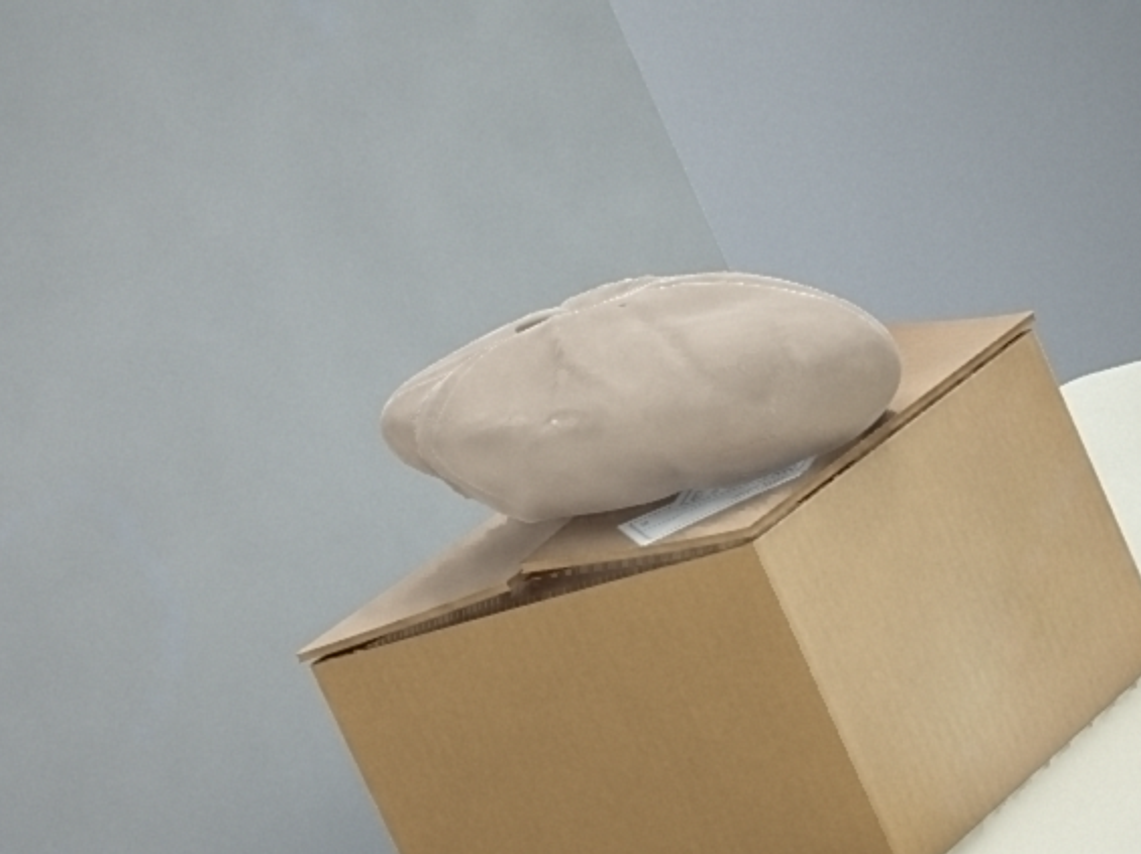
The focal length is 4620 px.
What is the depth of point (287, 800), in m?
2.225
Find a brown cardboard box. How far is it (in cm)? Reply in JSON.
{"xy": [909, 622], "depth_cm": 179.5}
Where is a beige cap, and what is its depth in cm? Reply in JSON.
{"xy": [641, 429], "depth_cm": 176.5}
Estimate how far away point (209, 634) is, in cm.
220.8
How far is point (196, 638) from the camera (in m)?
2.202
